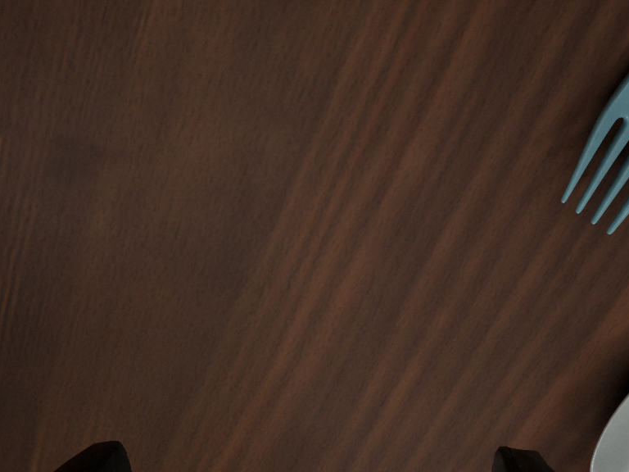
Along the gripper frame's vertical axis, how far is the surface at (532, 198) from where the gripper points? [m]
The gripper should go 0.020 m down.
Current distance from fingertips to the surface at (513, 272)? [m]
Looks like 0.139 m.
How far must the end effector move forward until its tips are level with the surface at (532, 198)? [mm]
Around 121 mm forward.
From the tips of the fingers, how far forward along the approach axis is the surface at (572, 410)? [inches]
4.9 in or so.
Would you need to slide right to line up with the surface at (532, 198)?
yes
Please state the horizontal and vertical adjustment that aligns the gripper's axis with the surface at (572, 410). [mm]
It's 76 mm to the right and 90 mm down in the gripper's frame.
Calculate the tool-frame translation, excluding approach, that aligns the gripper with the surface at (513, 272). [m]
In the end effector's frame, pointing the fingers straight at the surface at (513, 272) calls for a shift of 0.052 m to the right and 0.042 m down.
